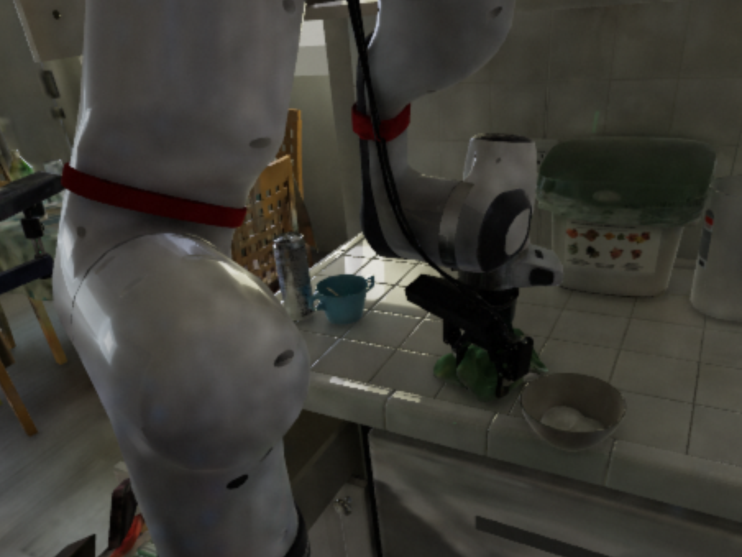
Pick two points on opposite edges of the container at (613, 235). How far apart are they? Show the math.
Physical size ~ 28.5 cm
Edges: (620, 297), (628, 136)
Size in pixels = sqrt((628 - 620)**2 + (297 - 136)**2) = 161 px
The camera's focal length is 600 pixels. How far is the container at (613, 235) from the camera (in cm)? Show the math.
Distance = focal length * physical size / size in pixels = 600 * 28.5 / 161 = 106.2 cm
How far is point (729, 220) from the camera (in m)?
0.919
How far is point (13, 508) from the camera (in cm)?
212.4
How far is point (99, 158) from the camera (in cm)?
32.8
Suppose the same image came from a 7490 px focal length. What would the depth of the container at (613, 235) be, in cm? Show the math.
Distance = focal length * physical size / size in pixels = 7490 * 28.5 / 161 = 1325.9 cm
